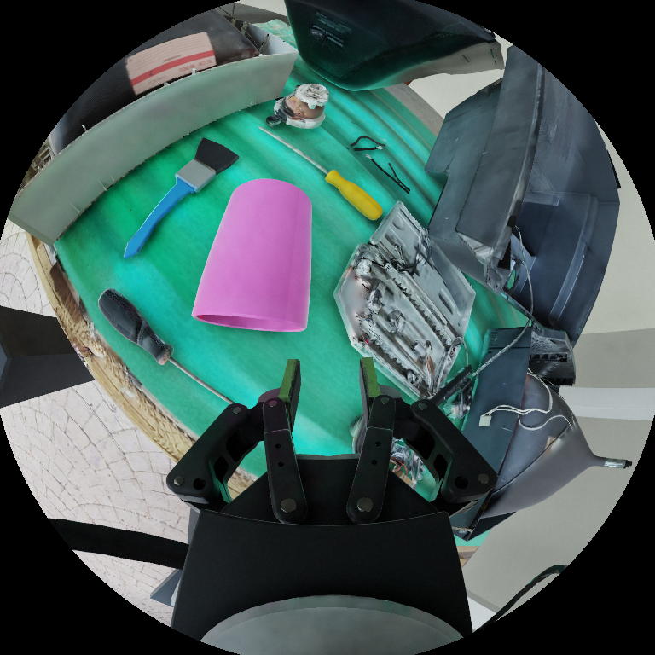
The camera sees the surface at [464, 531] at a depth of 256 mm.
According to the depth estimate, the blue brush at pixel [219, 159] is 237 mm from the camera.
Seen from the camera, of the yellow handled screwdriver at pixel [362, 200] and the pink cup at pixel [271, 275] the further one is the yellow handled screwdriver.
